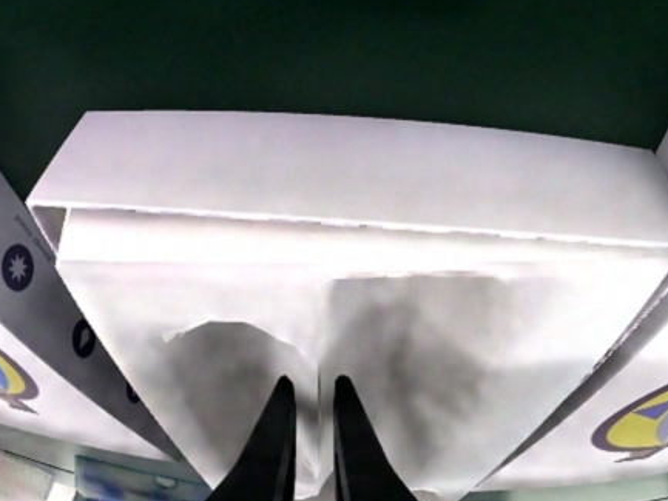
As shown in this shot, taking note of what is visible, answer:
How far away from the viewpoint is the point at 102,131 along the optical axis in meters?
0.07

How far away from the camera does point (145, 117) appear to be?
0.08 meters

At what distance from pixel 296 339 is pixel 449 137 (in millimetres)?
40

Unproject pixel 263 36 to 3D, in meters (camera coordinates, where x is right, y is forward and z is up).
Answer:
(-0.011, 0.066, 0.032)

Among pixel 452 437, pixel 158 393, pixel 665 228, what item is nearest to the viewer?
pixel 665 228

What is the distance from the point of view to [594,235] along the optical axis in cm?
6.1

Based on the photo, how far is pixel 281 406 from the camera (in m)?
0.09

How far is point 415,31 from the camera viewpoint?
6.4 centimetres

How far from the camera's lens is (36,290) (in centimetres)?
10.3

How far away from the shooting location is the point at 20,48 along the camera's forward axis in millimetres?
67

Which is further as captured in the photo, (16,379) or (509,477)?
(509,477)

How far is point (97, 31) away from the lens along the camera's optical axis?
66mm

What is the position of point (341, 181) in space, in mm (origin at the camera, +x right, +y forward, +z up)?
(1, 66, 10)

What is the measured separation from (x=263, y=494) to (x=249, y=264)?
36 mm

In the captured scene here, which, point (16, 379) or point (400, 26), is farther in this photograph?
point (16, 379)

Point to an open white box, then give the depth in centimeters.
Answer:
(472, 178), 6.7 centimeters

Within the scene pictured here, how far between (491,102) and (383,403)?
0.308 ft

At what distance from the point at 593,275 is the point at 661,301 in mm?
24
